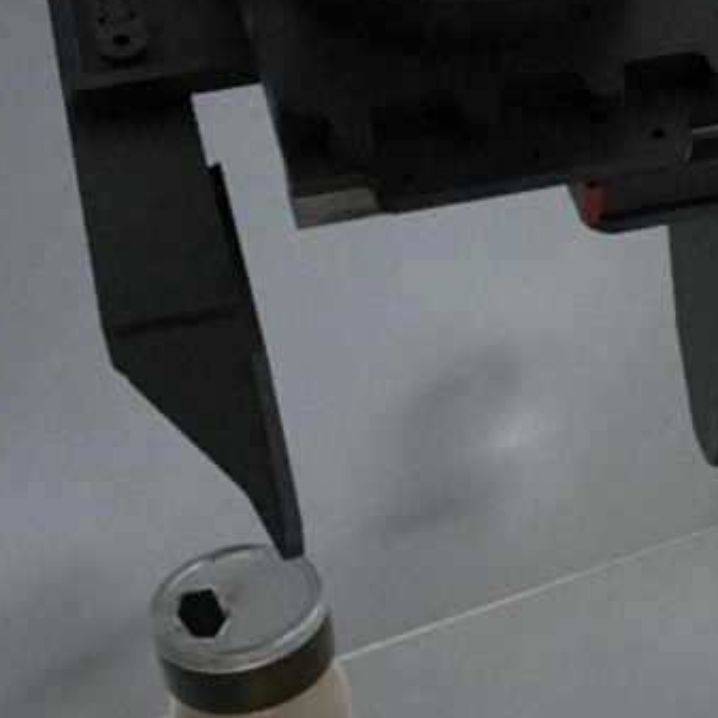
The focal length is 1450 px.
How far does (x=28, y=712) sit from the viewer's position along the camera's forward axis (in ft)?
1.78

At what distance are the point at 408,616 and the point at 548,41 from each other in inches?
15.28

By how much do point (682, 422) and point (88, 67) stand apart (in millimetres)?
385

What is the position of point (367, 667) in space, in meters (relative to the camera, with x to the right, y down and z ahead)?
(0.003, 0.125, 0.579)

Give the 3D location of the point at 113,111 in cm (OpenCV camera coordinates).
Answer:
(-4.2, -4.2, 25.9)

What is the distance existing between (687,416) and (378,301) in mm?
155

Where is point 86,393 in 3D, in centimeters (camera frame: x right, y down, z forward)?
(-9.2, 1.2, 49.3)

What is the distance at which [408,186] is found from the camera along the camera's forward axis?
0.22 m

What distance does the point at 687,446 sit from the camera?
60.0cm

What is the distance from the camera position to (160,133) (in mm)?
256

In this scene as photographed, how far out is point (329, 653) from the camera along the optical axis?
432mm

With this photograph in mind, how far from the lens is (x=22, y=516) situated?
505 mm

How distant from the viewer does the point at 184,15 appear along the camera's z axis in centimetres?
27.0

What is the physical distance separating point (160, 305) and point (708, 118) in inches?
3.58

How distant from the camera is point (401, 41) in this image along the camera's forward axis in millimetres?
232

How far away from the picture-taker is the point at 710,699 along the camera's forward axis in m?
0.54
